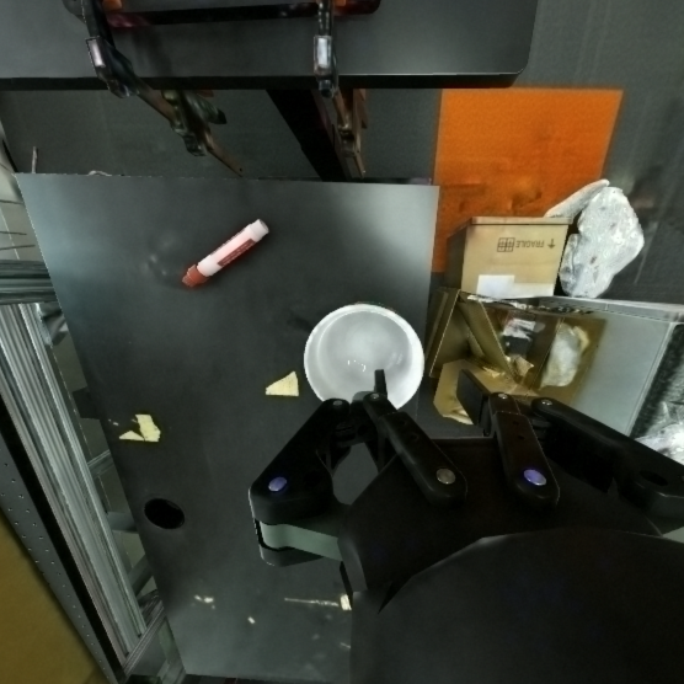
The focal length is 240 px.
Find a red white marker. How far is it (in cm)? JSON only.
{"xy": [210, 268], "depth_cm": 28.6}
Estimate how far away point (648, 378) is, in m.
0.542
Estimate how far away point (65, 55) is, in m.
0.250
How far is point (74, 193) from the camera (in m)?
0.283
